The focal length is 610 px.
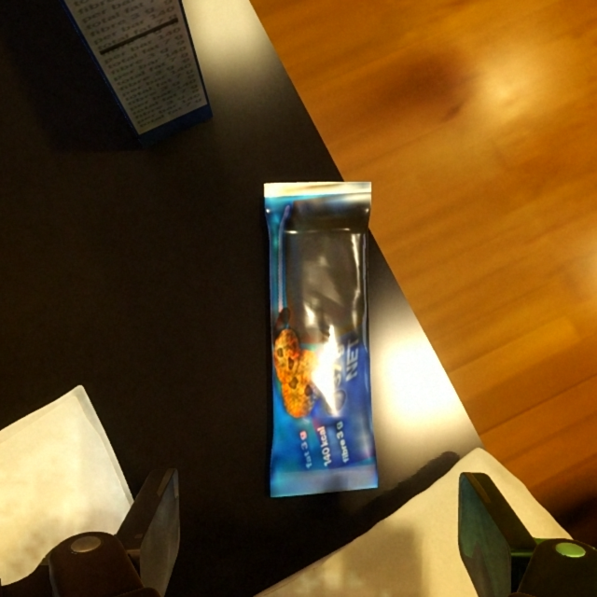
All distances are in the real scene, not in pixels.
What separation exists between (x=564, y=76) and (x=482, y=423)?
2.165 ft

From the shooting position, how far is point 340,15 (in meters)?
1.16

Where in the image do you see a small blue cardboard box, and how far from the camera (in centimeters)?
(169, 96), 26.6 centimeters

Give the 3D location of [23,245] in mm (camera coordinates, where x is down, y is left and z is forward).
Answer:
(-25, 129, 288)

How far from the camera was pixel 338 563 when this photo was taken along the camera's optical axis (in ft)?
0.70

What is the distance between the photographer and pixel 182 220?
0.955 feet

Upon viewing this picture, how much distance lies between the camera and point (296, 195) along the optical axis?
0.28m

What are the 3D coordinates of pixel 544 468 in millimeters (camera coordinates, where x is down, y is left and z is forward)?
(278, -402, 1000)

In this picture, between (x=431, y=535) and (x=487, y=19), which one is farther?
(x=487, y=19)

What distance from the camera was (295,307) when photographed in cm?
26.3

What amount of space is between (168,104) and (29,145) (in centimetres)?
7.9

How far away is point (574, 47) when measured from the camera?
115.0 cm

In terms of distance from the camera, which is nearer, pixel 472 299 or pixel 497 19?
pixel 472 299

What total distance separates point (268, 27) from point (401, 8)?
0.26 metres

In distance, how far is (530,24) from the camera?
3.803 ft

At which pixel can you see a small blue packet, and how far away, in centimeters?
(327, 436), 25.5 centimeters

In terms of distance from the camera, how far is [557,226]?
42.58 inches

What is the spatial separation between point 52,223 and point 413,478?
20.4 cm

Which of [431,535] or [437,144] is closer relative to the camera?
[431,535]
